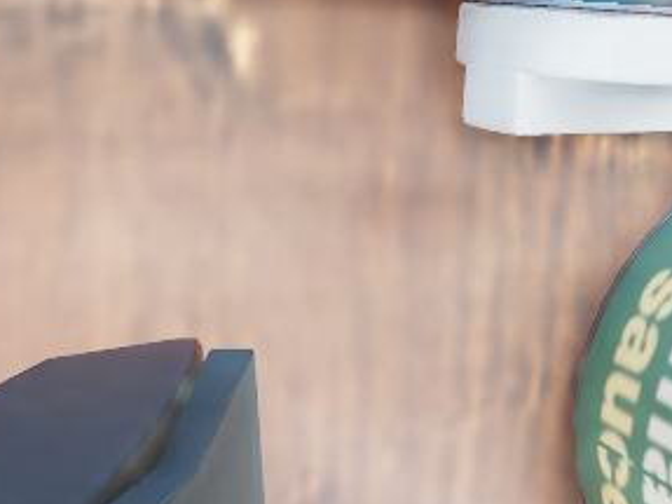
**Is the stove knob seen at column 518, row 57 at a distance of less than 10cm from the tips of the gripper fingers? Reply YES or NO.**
YES.

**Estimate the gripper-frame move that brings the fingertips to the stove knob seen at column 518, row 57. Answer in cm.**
Right by 0.5cm, up by 2.0cm, forward by 4.6cm.

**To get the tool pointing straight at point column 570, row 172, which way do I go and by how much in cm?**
Right by 1.3cm, up by 0.2cm.

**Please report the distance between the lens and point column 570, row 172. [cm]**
~14.6cm.

